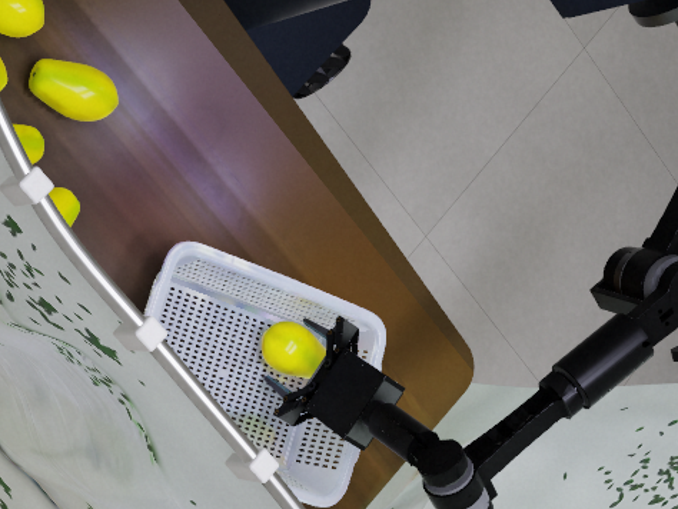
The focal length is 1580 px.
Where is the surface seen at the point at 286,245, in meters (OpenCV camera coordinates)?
(-0.070, -0.013, 2.122)

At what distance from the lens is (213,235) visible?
81.13 inches

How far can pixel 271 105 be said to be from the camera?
6.941 ft

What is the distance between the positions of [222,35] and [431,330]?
0.519 meters

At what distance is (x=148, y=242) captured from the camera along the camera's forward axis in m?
2.008

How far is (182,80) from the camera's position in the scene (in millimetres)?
2043

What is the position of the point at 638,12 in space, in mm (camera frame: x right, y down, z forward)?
(349, -283, 1840)

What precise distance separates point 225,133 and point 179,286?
8.46 inches

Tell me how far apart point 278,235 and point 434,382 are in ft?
1.082

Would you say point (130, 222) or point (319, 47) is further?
point (319, 47)

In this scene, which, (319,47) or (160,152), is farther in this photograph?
(319,47)

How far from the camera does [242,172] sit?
2.088 m

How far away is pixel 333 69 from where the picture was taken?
2910 mm

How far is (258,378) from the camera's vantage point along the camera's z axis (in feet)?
6.823

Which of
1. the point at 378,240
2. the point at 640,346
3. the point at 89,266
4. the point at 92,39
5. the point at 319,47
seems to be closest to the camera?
the point at 89,266

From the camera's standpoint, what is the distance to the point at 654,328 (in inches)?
74.07

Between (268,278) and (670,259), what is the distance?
0.497 metres

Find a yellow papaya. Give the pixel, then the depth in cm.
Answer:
(281, 341), 203.4 cm
